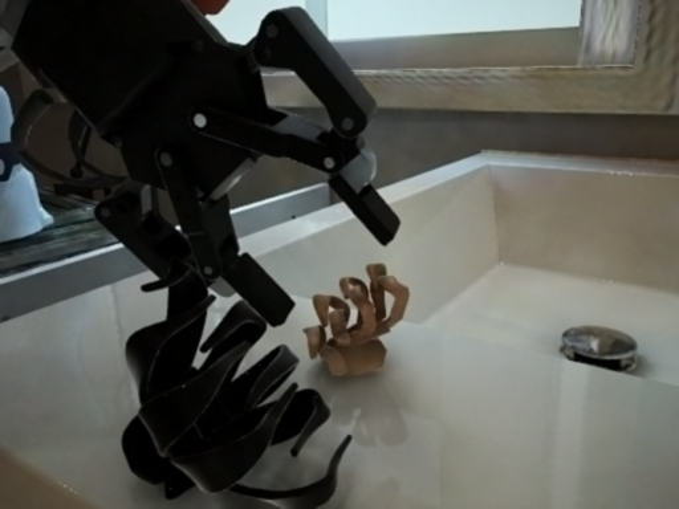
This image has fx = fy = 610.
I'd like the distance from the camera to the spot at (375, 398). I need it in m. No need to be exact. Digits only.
0.27
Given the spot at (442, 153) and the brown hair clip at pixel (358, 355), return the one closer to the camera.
brown hair clip at pixel (358, 355)
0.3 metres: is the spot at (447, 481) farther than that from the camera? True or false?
False.
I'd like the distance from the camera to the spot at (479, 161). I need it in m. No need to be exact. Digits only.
0.89
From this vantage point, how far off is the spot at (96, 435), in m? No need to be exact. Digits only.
0.25
